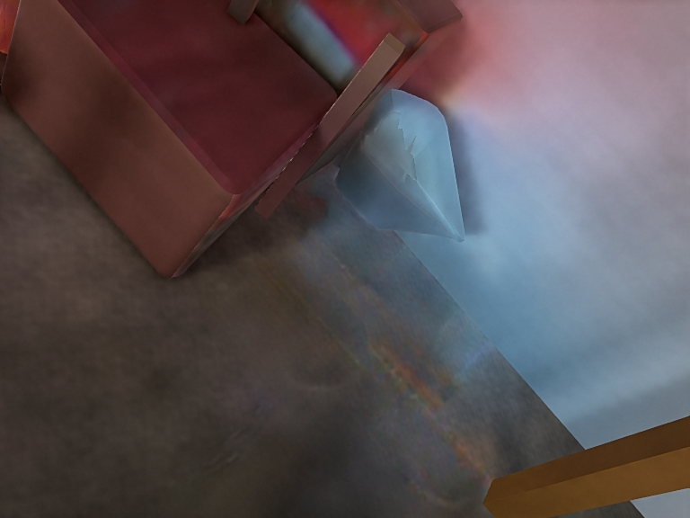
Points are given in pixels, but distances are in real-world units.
line length pixel (13,106) to pixel (196,172) ... 0.293 m
pixel (13,106) depth ... 0.734 m
pixel (184,196) distance from lens ... 0.645 m
camera-to-pixel (186,104) distance ... 0.635 m
spatial distance pixel (186,104) to pixel (86,175) ... 0.177 m
pixel (179,155) observed depth ... 0.618 m
